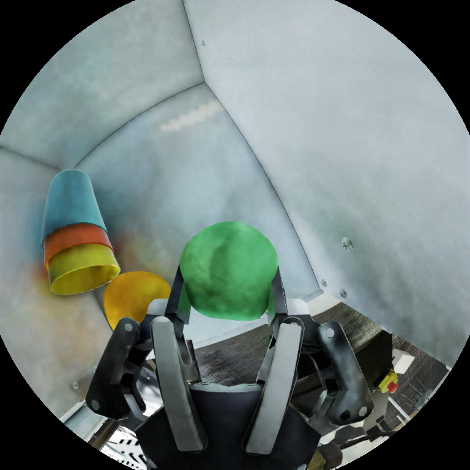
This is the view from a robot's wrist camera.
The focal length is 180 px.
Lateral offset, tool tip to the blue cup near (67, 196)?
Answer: 15.0cm to the left
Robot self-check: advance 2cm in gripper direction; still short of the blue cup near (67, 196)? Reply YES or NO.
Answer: YES
